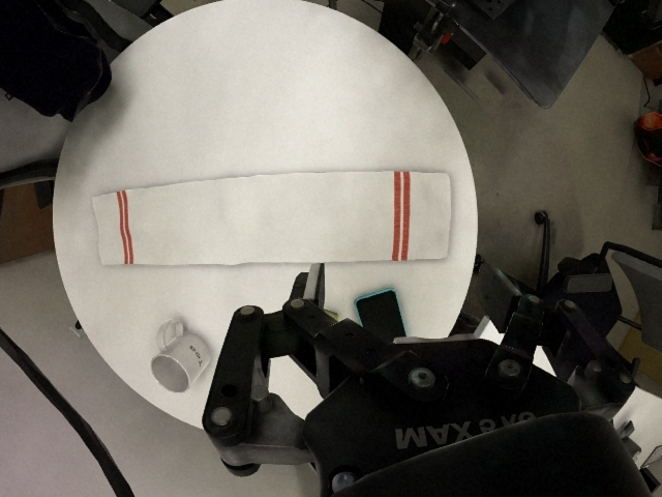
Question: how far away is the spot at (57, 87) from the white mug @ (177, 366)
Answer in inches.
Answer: Just about 20.8 inches.

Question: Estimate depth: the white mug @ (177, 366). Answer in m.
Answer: Somewhere near 0.496 meters.

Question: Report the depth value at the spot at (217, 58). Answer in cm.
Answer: The spot at (217, 58) sits about 41.9 centimeters away.

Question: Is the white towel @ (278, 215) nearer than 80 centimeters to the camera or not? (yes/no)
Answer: yes

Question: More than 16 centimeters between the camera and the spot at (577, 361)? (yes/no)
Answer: no

